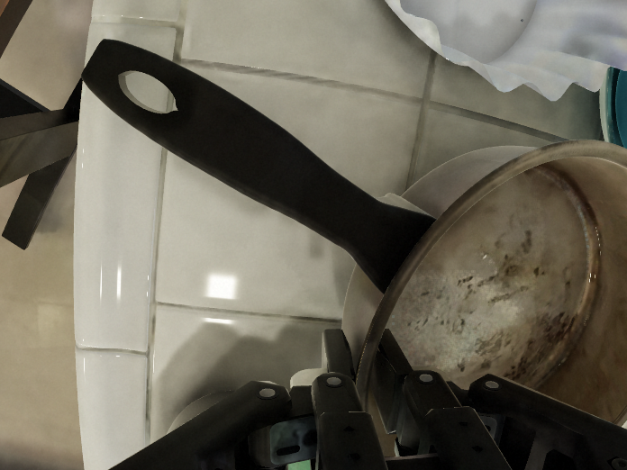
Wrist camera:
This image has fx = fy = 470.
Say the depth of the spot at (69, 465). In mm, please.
Approx. 1281 mm.

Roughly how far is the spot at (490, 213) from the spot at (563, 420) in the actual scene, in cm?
Approx. 11.3 cm.

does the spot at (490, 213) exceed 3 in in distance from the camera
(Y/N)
Y.

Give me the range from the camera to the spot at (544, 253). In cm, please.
Approx. 21.2 cm.

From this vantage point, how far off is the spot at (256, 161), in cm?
Approx. 12.6 cm.

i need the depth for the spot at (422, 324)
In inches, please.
Approx. 8.2 in.

